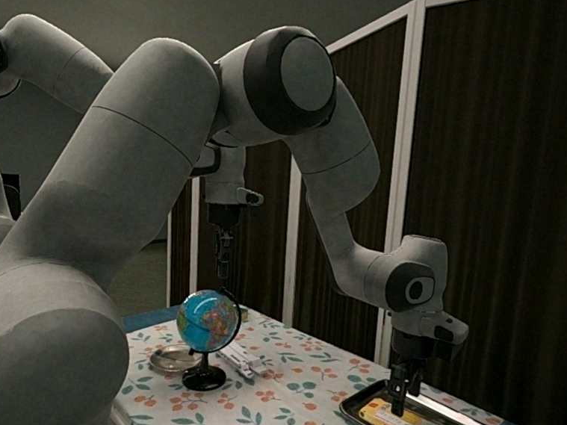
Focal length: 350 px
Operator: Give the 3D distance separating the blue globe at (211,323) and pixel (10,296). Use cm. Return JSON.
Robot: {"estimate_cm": 54.8}
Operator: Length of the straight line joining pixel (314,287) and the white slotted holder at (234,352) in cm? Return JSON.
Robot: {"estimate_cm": 55.7}
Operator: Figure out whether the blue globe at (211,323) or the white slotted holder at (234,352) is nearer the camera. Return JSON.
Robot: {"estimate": "blue globe"}
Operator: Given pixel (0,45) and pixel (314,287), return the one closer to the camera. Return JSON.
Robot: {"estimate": "pixel (0,45)"}
